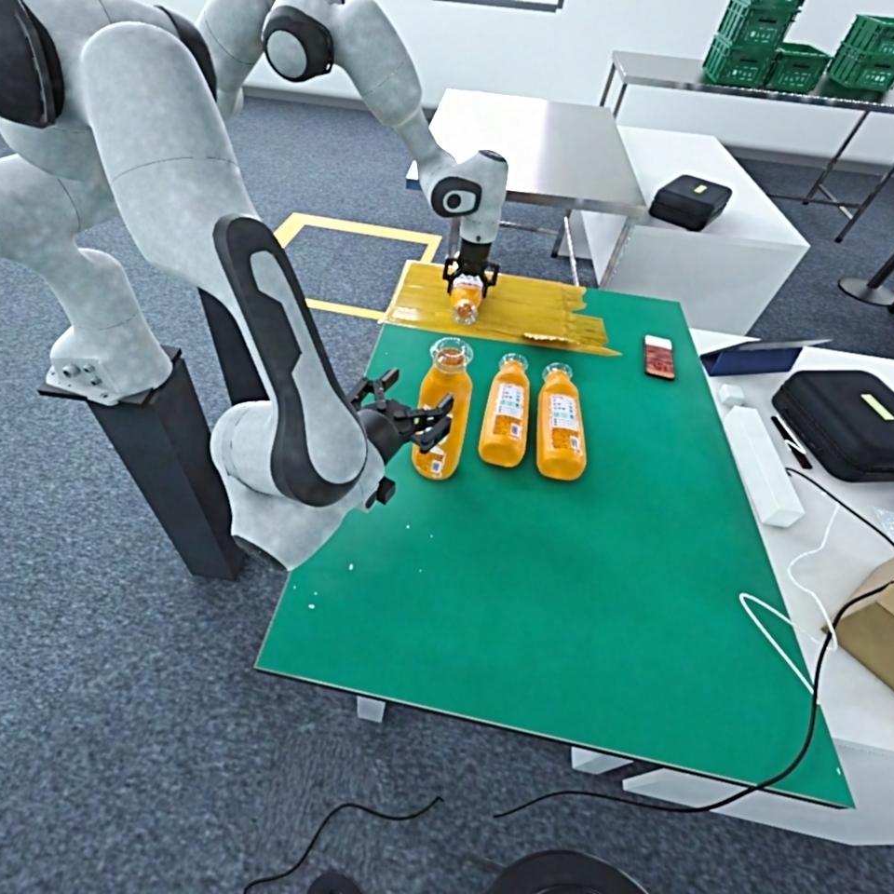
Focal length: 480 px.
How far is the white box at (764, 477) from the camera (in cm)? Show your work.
Actual size ≈ 27.1 cm
Opposite edges: (732, 408), (787, 526)
Size in pixels = √((787 − 732)² + (526 − 408)²) = 130 px
Distance from the camera = focal length × actual size ÷ size in pixels = 480 × 27.1 ÷ 130 = 100.1 cm
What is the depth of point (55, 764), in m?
1.157
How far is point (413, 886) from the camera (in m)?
1.050
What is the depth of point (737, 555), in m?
0.834
